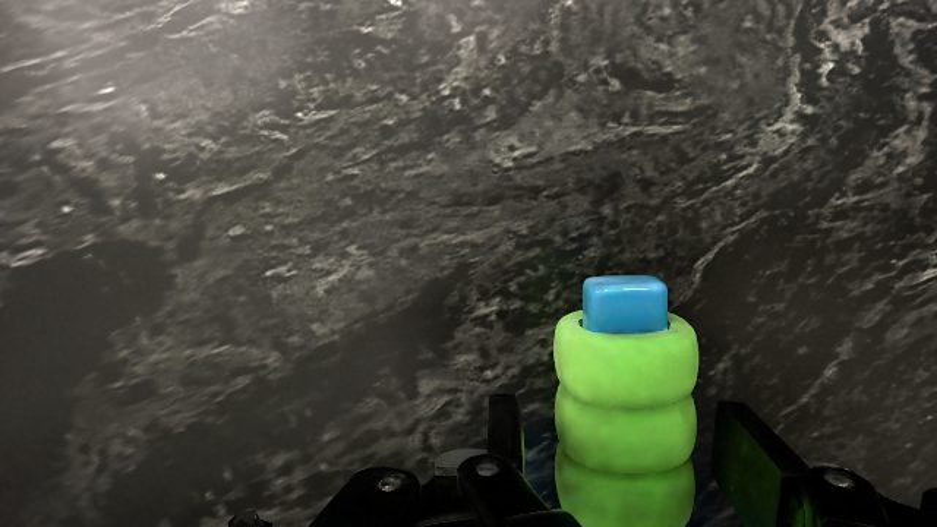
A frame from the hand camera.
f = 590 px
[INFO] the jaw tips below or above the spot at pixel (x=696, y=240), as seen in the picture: below
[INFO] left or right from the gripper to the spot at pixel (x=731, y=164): right
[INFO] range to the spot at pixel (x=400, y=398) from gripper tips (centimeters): 7.0
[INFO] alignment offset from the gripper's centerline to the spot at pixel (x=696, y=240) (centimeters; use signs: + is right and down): 3.1, -4.7
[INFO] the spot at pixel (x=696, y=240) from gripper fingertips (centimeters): 6.5
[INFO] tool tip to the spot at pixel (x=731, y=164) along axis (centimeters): 3.2
